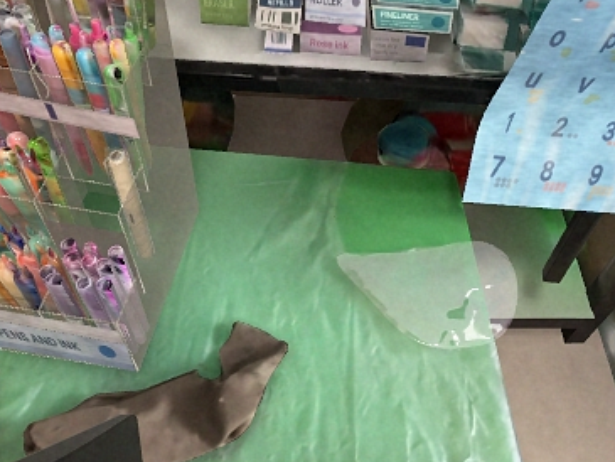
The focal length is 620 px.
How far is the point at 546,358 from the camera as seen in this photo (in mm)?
1155

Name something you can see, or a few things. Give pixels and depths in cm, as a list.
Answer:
- pen [22,282]: 49.6 cm

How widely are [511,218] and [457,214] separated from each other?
50.9 centimetres

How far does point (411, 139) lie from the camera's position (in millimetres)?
986

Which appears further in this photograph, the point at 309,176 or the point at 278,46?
the point at 309,176

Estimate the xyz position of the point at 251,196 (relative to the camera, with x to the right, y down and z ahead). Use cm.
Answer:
(-6.2, -4.0, 72.0)

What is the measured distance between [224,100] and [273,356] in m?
0.61

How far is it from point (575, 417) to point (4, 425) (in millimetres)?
921

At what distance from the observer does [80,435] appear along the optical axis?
0.10m

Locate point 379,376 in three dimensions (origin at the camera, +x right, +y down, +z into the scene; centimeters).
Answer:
(7.1, 14.0, 60.1)

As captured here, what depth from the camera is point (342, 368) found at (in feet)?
1.99

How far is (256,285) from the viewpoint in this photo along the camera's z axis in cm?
65.4

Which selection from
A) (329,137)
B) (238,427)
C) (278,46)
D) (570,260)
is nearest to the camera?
(238,427)

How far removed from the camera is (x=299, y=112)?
51.61 inches

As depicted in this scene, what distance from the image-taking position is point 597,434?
1.07 meters

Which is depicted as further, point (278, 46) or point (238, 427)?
point (278, 46)

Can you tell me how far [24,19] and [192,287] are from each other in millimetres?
301

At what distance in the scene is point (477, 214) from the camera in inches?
46.25
